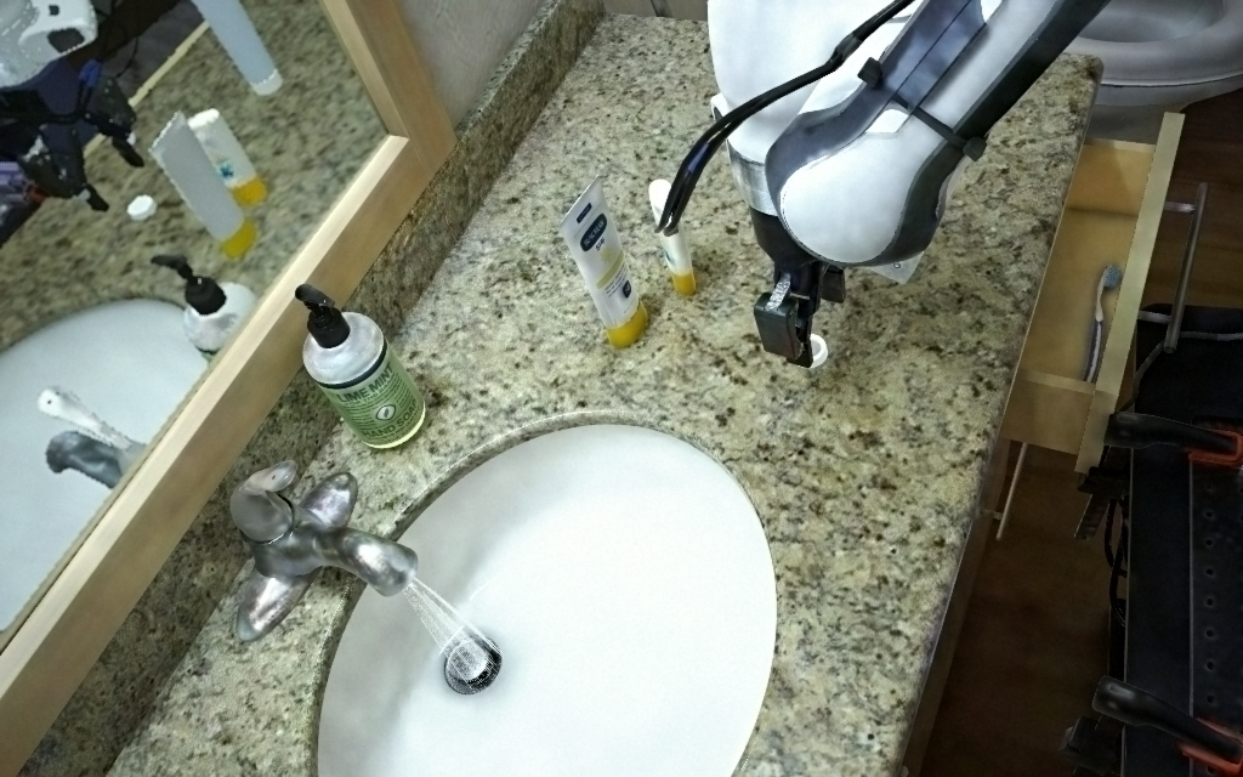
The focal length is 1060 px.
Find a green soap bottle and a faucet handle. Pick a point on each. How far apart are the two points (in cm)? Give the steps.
Green soap bottle: at (385, 420), depth ≈ 90.6 cm
Faucet handle: at (251, 502), depth ≈ 81.2 cm
Offset in the image plane ≈ 10.1 cm
Depth offset = 90.6 − 81.2 = 9.4 cm
Straight-line distance = √(offset in the image plane² + depth offset²) = √(10.1² + 9.4²) = 13.8 cm
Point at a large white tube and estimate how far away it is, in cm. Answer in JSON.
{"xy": [611, 271], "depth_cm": 89.4}
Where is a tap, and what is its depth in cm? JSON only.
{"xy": [304, 559], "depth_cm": 83.3}
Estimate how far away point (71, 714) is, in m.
0.775
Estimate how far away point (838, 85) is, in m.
0.566
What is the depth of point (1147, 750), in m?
0.779
